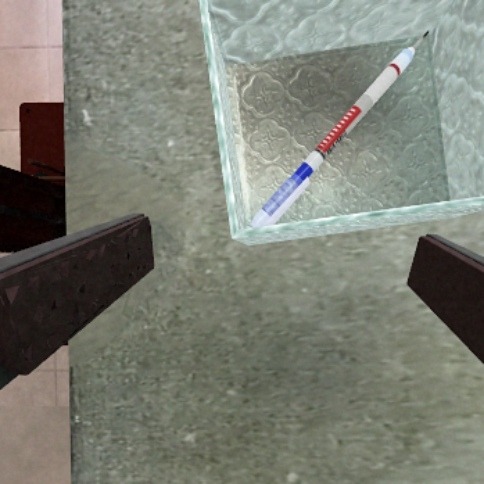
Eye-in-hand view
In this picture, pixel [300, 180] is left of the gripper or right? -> Right.
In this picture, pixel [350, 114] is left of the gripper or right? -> Right.
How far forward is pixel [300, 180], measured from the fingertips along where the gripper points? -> 9.8 cm.
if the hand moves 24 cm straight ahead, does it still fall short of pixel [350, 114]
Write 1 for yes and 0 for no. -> 0
